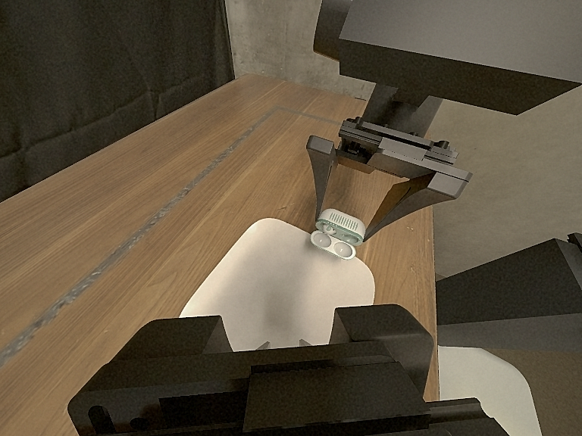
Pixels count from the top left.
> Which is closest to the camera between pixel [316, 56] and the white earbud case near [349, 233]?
the white earbud case near [349, 233]
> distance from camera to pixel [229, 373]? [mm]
32 mm
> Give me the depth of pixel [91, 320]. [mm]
221 mm
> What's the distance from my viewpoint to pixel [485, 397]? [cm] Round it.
58 cm
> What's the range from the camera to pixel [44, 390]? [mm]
184 mm
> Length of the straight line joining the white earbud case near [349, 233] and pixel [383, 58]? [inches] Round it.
6 in
